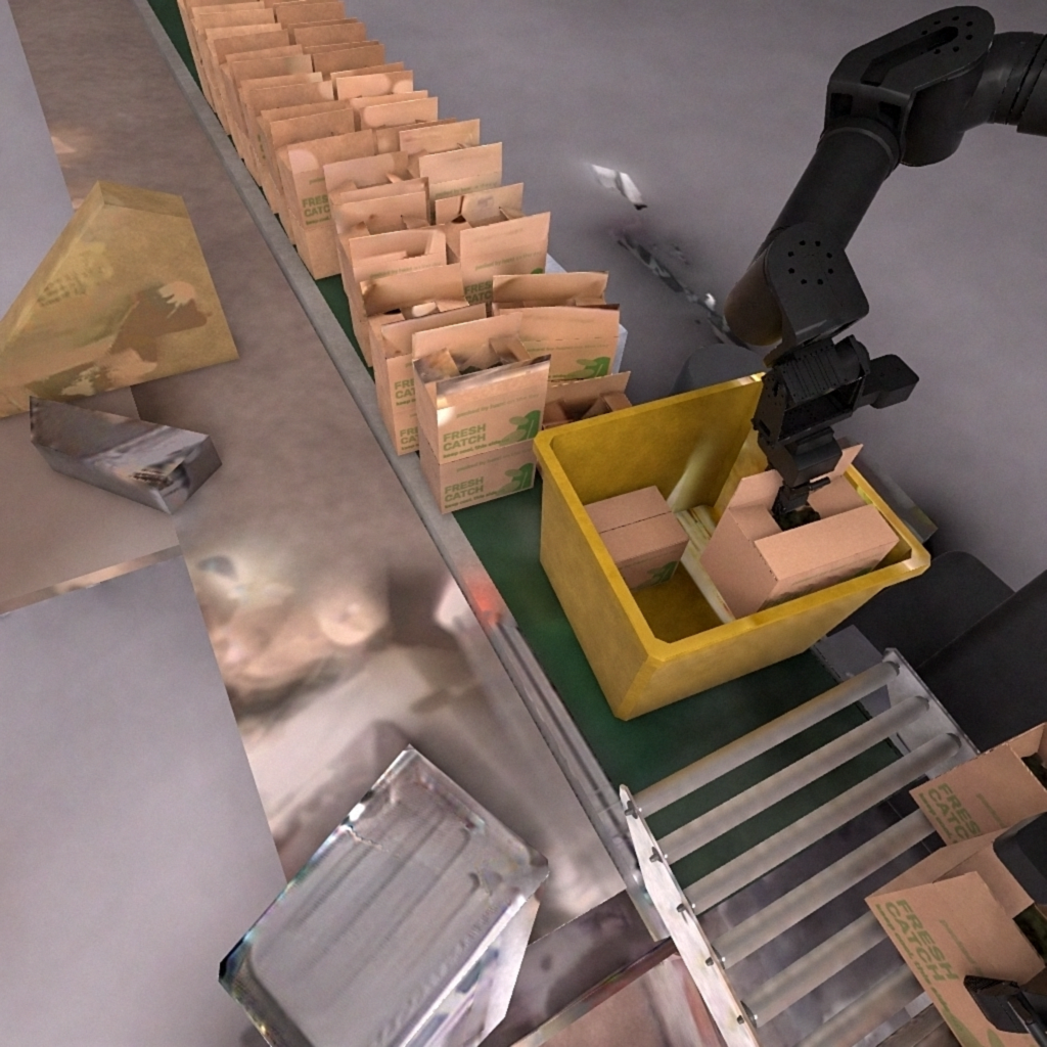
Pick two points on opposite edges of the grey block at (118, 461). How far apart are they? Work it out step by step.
Physical span ≈ 13.8 cm
Opposite edges: (112, 492), (128, 417)
Span in pixels = √((128 − 112)² + (492 − 417)²) = 77 px
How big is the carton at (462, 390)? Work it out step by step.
Physical span ≈ 21.4 cm
Opposite edges: (416, 400), (547, 373)
Span in pixels = √((547 − 416)² + (400 − 373)²) = 134 px
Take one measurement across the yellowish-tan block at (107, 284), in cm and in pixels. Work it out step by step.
Physical span ≈ 35.8 cm
Opposite edges: (8, 309), (204, 260)
Span in pixels = √((204 − 8)² + (309 − 260)²) = 202 px
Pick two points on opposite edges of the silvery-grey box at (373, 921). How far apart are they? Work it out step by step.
Physical span ≈ 29.5 cm
Opposite edges: (305, 863), (495, 1027)
Span in pixels = √((495 − 305)² + (1027 − 863)²) = 251 px
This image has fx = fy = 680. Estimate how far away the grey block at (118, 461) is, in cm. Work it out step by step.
Distance from the camera = focal length × physical span / span in pixels = 680 × 13.8 / 77 = 121.9 cm
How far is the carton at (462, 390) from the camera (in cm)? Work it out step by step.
Distance from the camera = focal length × physical span / span in pixels = 680 × 21.4 / 134 = 108.6 cm
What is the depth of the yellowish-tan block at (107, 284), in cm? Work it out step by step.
Distance from the camera = focal length × physical span / span in pixels = 680 × 35.8 / 202 = 120.5 cm
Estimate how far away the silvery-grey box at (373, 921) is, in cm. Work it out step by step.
Distance from the camera = focal length × physical span / span in pixels = 680 × 29.5 / 251 = 79.9 cm
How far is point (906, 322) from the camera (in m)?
2.256
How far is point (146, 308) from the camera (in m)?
1.271
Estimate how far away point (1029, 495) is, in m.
1.841
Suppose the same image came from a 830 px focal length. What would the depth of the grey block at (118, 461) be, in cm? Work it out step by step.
Distance from the camera = focal length × physical span / span in pixels = 830 × 13.8 / 77 = 148.8 cm
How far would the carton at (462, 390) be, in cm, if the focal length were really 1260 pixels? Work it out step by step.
Distance from the camera = focal length × physical span / span in pixels = 1260 × 21.4 / 134 = 201.2 cm
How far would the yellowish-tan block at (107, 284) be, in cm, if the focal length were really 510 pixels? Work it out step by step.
Distance from the camera = focal length × physical span / span in pixels = 510 × 35.8 / 202 = 90.4 cm
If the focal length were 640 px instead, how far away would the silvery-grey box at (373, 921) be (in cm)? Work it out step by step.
Distance from the camera = focal length × physical span / span in pixels = 640 × 29.5 / 251 = 75.2 cm
